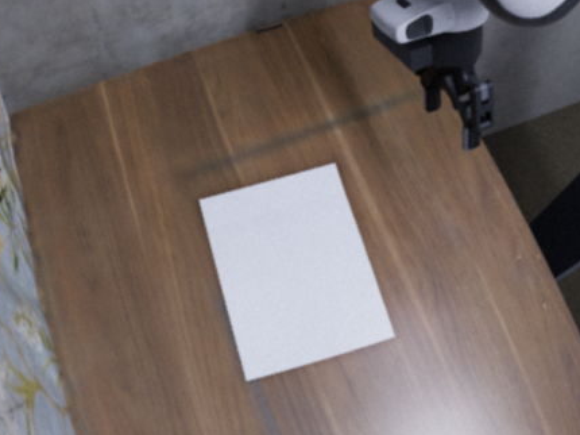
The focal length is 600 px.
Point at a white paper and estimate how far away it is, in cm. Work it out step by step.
Location: (261, 273)
Endpoints: (272, 181), (321, 360)
Size in the image = √((321 - 272)² + (360 - 181)²) = 186 px
Actual size ≈ 27.7 cm
Depth = focal length × actual size / size in the image = 600 × 27.7 / 186 = 89.4 cm
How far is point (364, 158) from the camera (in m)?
0.93
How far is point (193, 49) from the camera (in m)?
1.06
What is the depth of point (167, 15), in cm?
96.8
